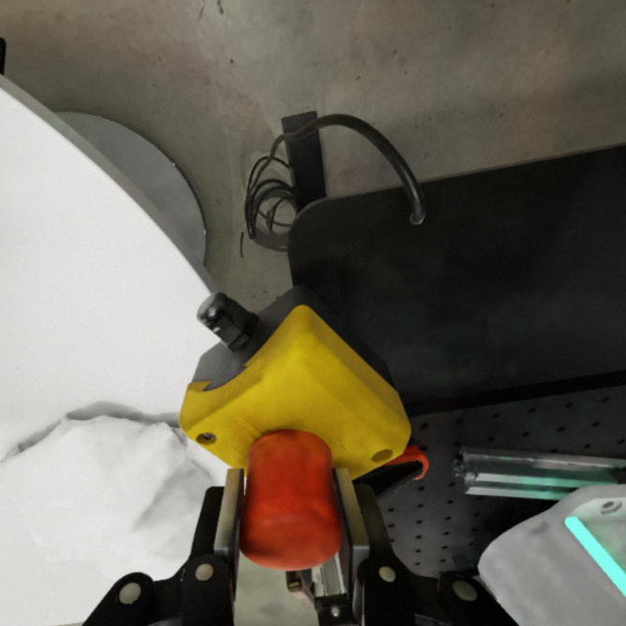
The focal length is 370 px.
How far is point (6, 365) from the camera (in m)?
0.341
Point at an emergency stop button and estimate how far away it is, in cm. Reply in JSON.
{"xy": [301, 371], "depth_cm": 13.5}
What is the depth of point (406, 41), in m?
0.802
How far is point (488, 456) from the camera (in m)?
0.273
